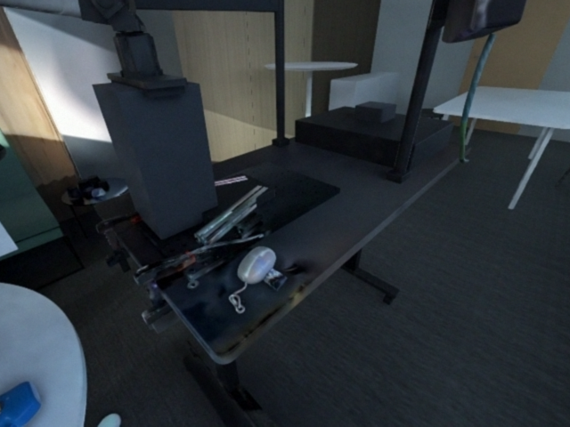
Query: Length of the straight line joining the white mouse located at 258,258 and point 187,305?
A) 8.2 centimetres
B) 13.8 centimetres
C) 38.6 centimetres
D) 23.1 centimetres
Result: B
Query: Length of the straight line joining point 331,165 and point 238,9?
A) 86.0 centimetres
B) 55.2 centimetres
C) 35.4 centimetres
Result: B
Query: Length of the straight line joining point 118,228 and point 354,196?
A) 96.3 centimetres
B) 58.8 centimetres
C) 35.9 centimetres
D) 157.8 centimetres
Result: B
